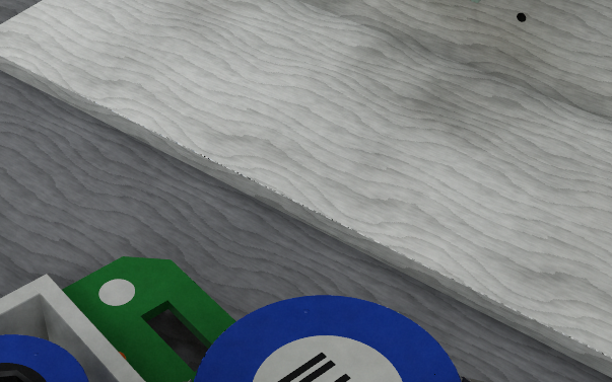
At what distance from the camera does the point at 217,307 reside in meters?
0.307

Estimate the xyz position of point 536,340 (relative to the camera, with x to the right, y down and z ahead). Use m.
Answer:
(0.074, 0.048, 0.332)

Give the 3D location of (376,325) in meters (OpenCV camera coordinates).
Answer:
(0.016, 0.032, 0.240)

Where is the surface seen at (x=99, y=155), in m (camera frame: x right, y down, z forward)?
(-0.080, -0.014, 0.395)

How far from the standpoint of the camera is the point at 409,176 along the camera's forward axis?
1.237 feet

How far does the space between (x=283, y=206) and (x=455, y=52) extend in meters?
0.113

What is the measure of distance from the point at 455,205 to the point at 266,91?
9.5cm

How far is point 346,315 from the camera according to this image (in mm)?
242

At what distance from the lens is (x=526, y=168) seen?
1.254 ft

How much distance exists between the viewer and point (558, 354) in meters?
0.329

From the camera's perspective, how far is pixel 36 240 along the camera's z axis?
359mm

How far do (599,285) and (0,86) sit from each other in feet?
0.829

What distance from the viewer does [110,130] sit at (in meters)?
0.407

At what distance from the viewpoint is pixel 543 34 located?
1.316 ft

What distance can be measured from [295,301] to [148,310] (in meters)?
0.076

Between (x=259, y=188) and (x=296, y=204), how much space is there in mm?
17

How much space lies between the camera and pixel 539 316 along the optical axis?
328mm

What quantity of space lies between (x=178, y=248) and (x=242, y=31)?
0.127 m
